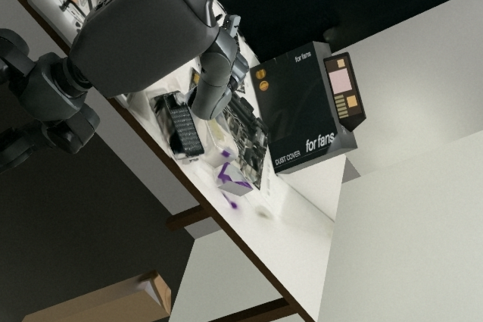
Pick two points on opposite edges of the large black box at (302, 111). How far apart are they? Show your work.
Actual size ≈ 34.3 cm
Opposite edges: (286, 52), (317, 163)
Apparent size = √((317 - 286)² + (163 - 52)²) = 115 px
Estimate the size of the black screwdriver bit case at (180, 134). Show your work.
Actual size ≈ 17.2 cm
Opposite edges: (165, 93), (189, 158)
Apparent size = √((189 - 165)² + (158 - 93)²) = 69 px
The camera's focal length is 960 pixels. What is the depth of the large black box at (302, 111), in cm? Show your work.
Depth = focal length · actual size / apparent size = 960 · 34.3 / 115 = 286.3 cm
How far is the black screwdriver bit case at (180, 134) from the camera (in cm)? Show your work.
Depth = focal length · actual size / apparent size = 960 · 17.2 / 69 = 239.3 cm
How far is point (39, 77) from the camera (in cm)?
207.3
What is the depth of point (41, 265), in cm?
292.7
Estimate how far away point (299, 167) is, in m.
2.816
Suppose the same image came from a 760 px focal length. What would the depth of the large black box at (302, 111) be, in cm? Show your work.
Depth = focal length · actual size / apparent size = 760 · 34.3 / 115 = 226.7 cm
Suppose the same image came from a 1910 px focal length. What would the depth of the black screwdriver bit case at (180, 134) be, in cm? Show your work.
Depth = focal length · actual size / apparent size = 1910 · 17.2 / 69 = 476.1 cm
